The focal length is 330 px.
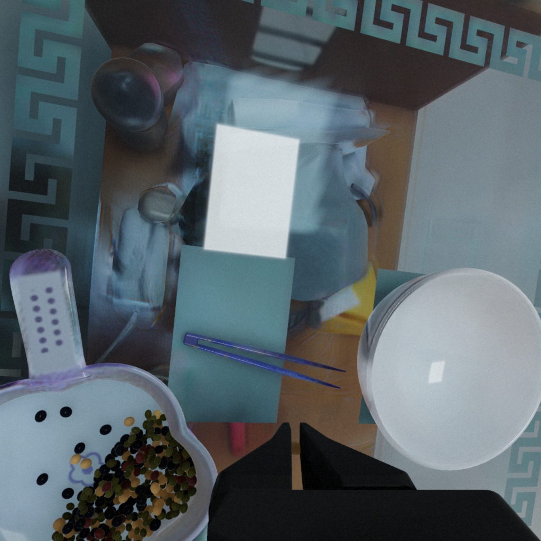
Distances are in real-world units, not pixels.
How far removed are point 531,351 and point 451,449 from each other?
0.081 metres

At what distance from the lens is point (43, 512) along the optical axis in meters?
0.205

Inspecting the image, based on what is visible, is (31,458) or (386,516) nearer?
(386,516)

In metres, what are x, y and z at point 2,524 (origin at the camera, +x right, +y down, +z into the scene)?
(-0.162, 0.153, 0.199)

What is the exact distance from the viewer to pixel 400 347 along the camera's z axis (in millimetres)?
241

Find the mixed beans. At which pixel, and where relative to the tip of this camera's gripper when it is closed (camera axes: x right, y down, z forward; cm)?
[112, 485], offset (-10.8, 5.4, 4.6)

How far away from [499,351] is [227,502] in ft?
0.742

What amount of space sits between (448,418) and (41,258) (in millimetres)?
273

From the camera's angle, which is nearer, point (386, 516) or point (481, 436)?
point (386, 516)

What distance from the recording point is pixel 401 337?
0.789ft

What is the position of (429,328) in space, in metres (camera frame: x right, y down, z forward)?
(0.118, 0.043, 0.243)

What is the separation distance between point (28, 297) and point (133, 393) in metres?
0.085

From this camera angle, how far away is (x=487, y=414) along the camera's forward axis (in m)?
0.220

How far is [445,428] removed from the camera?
222 mm

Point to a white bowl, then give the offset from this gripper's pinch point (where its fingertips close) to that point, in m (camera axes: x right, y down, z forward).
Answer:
(459, 352), offset (0.128, -0.018, 0.085)

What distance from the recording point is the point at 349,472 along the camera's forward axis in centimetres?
8.5

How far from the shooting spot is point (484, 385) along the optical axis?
23.0cm

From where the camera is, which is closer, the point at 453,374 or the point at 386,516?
the point at 386,516

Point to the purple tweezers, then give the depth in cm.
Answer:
[192, 337], 21.1 cm

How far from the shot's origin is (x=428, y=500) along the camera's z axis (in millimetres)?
76
